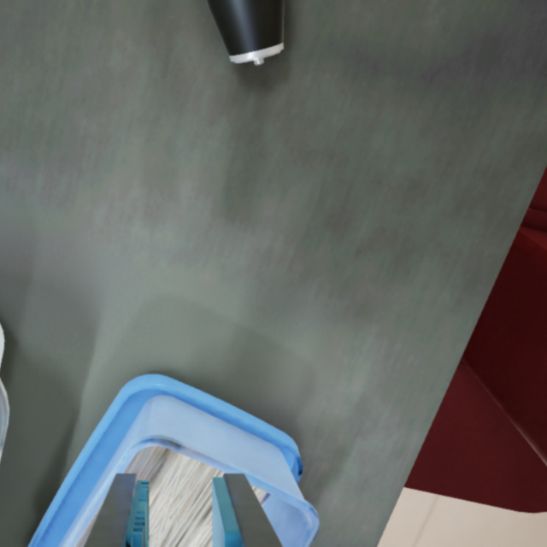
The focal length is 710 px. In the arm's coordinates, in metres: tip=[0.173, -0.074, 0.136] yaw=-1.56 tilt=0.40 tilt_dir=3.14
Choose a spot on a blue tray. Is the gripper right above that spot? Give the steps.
Blue tray: pixel (218, 437)
Spot straight below the gripper: (179, 373)
Gap right in the image ≈ 0.014 m
Gap up in the image ≈ -0.014 m
Image right, in the arm's axes = (cos(yaw), sin(yaw)) = (cos(-1.56), sin(-1.56)) = (0.011, -1.000)
Image up, in the arm's axes = (-sin(yaw), cos(yaw)) = (1.000, 0.011)
Move = gap right × image right + gap up × image up = 0.014 × (0.011, -1.000) + (-0.014) × (1.000, 0.011) = (-0.014, -0.014) m
Goal = tip + move = (0.173, -0.074) + (-0.014, -0.014) = (0.159, -0.088) m
Length of the move = √((-0.014)² + (-0.014)²) = 0.01980 m
Lined up (within 0.02 m)? 0.01980 < 0.02, so yes
